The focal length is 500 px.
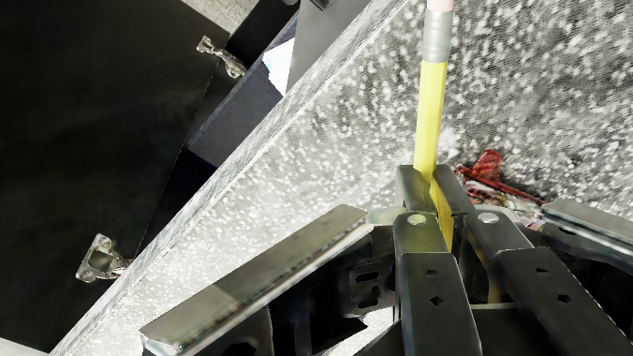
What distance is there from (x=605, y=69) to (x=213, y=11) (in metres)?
0.984

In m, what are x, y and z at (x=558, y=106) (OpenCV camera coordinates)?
(0.108, -0.032, 0.221)

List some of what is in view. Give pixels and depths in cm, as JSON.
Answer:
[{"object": "pencil", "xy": [442, 39], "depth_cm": 13.5}]

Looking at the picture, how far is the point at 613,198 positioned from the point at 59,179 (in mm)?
511

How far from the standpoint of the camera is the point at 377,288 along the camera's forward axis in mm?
123

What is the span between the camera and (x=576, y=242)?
11.5 cm

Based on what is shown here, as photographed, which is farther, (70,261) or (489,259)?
(70,261)

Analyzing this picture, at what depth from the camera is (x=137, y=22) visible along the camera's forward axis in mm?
831

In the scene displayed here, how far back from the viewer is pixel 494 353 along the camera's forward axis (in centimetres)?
8.6

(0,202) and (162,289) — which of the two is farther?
(0,202)

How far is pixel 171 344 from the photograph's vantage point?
83mm

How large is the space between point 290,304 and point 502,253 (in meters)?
0.046

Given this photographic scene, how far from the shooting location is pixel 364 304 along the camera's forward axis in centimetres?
12.4

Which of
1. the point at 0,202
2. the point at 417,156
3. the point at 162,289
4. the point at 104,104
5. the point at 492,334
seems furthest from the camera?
the point at 104,104

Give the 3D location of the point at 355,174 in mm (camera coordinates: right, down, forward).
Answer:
(20, -1, 248)

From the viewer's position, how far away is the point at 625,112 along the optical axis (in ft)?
0.727

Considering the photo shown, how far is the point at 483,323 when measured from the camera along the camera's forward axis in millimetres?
94

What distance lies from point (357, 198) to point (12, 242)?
363 millimetres
